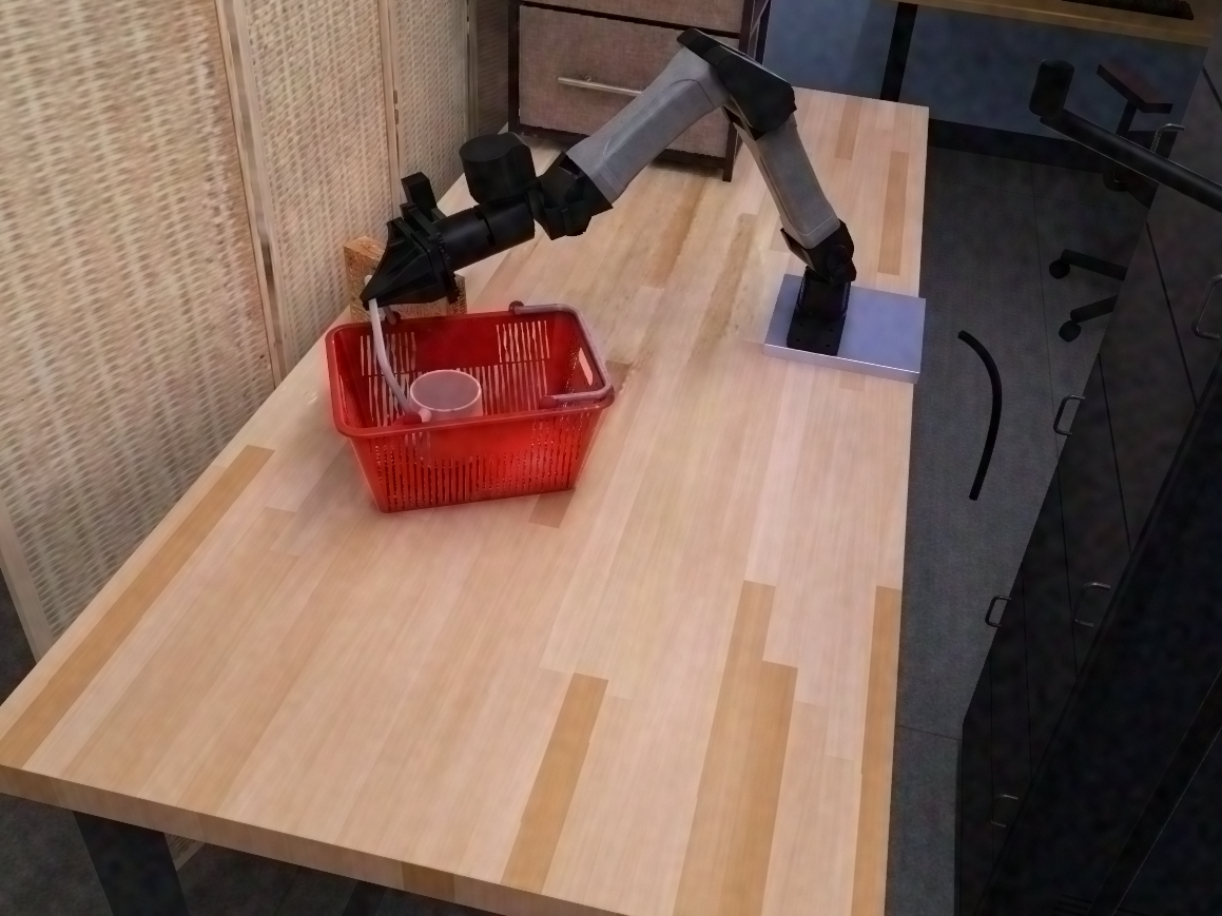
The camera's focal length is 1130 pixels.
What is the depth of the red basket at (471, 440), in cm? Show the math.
True size ≈ 28.2 cm
Opposite edges: (333, 412), (610, 377)
Apparent size = √((610 - 333)² + (412 - 377)²) = 279 px
Depth = focal length · true size / apparent size = 1130 · 28.2 / 279 = 114.2 cm
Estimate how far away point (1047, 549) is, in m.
1.543
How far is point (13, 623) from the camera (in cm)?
202.9
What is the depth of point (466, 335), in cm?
127.9
